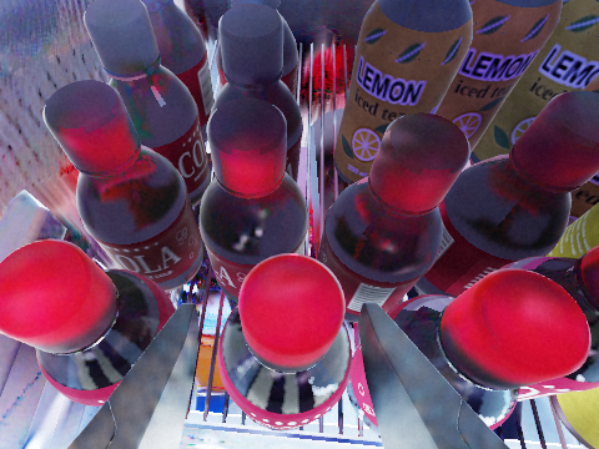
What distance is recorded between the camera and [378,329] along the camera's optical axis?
100 millimetres

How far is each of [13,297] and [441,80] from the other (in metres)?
0.193

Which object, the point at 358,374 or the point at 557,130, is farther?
the point at 358,374

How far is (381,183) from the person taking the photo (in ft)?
0.436

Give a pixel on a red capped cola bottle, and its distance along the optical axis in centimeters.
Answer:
[297,378], 11.7 centimeters

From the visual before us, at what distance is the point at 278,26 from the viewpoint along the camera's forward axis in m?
0.152

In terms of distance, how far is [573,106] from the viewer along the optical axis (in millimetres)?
135

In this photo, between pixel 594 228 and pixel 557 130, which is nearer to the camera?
pixel 557 130

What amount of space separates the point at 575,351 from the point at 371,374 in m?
0.046

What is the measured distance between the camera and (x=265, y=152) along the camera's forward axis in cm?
11.9

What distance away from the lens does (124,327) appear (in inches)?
4.70

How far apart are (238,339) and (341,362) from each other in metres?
0.035

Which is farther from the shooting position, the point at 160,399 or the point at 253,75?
the point at 253,75

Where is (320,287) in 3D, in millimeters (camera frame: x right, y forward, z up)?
(5, 96, -16)

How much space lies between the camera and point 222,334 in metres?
0.136

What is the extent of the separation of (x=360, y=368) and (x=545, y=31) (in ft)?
0.594

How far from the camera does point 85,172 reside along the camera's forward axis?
0.137 meters

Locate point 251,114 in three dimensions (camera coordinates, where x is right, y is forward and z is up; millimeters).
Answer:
(-17, 126, 37)
